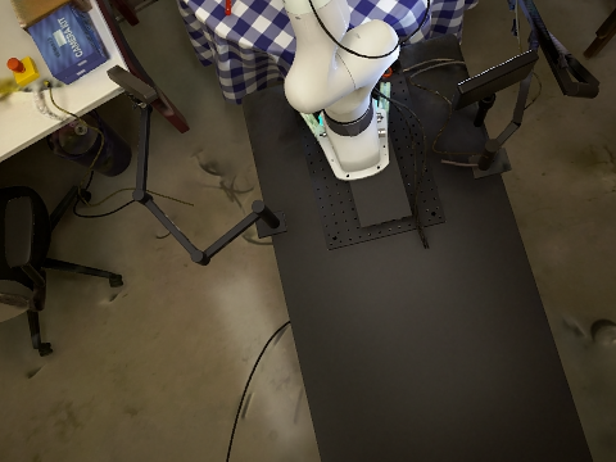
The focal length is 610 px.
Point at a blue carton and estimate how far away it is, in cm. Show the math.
Pixel: (68, 50)
Edge pixels: (41, 55), (87, 30)
Apparent size = sqrt((87 - 41)^2 + (55 - 30)^2) = 52 px
Actual size ≈ 16.0 cm
Distance from the camera = focal length * actual size / apparent size = 610 * 16.0 / 52 = 187.7 cm
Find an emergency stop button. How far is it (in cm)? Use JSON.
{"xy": [26, 75], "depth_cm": 190.7}
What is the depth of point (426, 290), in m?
1.52
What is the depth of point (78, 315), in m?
2.57
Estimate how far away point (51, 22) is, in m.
1.88
